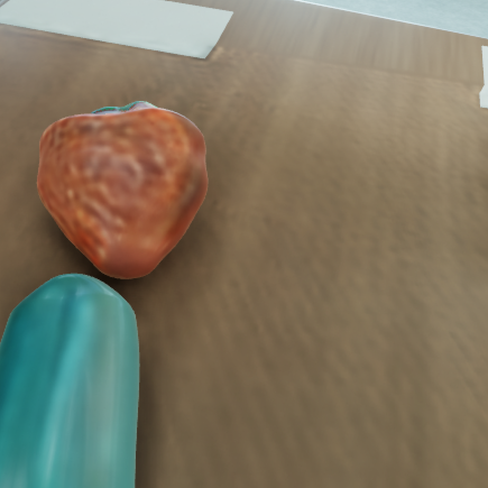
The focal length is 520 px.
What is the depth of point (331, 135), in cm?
17.7
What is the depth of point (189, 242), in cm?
14.3
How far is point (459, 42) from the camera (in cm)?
22.4
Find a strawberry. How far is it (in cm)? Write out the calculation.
Position in the image: (111, 214)
Endpoints: (64, 234), (183, 115)
Size in the image = √((183 − 64)² + (234 − 115)²) = 168 px
Actual size ≈ 3.8 cm
Depth = focal length × actual size / size in the image = 520 × 3.8 / 168 = 11.8 cm
